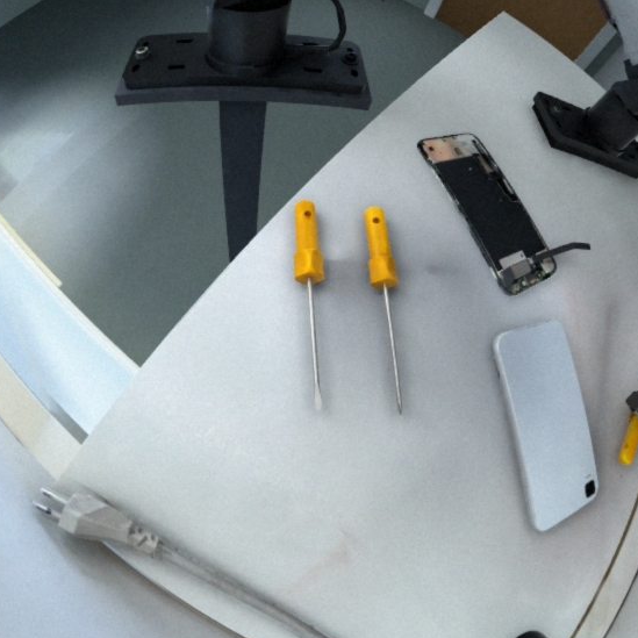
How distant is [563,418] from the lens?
234mm

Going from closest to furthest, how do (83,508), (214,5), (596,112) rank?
1. (83,508)
2. (214,5)
3. (596,112)

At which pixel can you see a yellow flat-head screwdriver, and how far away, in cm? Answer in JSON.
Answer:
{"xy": [629, 451], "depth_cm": 23.3}

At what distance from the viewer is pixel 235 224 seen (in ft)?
1.63

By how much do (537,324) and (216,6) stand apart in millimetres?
313

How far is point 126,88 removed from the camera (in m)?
0.24

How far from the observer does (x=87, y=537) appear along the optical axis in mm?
151

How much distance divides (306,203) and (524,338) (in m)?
0.18

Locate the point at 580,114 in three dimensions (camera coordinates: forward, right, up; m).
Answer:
(0.334, 0.311, 0.242)

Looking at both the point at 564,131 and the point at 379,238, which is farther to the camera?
the point at 564,131

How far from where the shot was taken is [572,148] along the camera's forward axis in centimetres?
32.8

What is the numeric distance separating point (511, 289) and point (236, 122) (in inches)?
10.91

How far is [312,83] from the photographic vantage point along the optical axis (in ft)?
0.85

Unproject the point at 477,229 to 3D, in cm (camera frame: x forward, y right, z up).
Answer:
(27.0, 12.1, 6.8)

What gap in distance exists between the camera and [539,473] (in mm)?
219

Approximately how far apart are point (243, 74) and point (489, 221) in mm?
224

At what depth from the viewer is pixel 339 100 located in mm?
275

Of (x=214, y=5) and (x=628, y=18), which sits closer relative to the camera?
(x=214, y=5)

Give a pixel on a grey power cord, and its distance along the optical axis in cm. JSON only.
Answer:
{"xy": [83, 508], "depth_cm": 15.6}

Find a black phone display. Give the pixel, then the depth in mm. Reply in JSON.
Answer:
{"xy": [524, 246], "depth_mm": 276}
